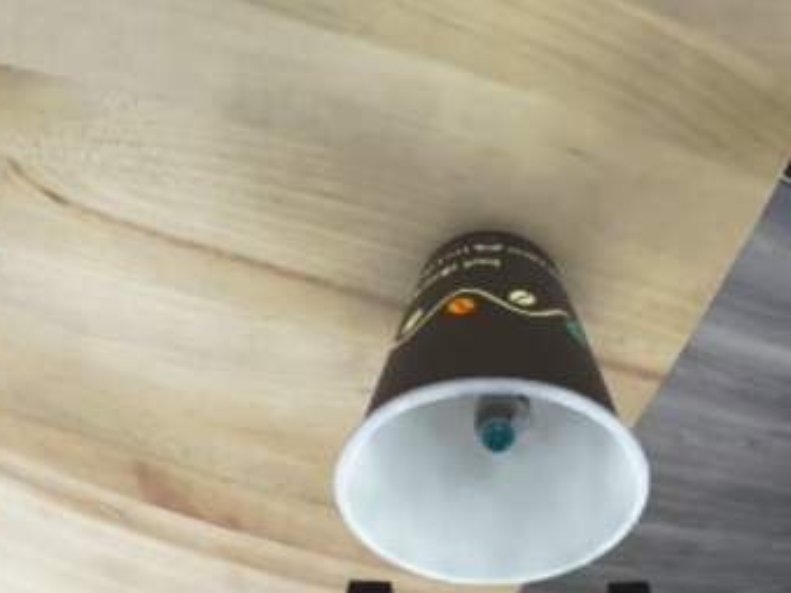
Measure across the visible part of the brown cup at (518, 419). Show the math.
Actual size ≈ 10.1 cm
Edges: (445, 580), (571, 303)
Apparent size = √((571 - 445)² + (580 - 303)²) = 304 px
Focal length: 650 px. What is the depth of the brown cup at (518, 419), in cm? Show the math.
Depth = focal length × actual size / apparent size = 650 × 10.1 / 304 = 21.6 cm
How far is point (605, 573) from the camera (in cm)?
185.3
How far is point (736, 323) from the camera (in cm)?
134.6
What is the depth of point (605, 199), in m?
0.243
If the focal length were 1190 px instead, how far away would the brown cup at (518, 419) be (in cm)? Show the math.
Depth = focal length × actual size / apparent size = 1190 × 10.1 / 304 = 39.5 cm
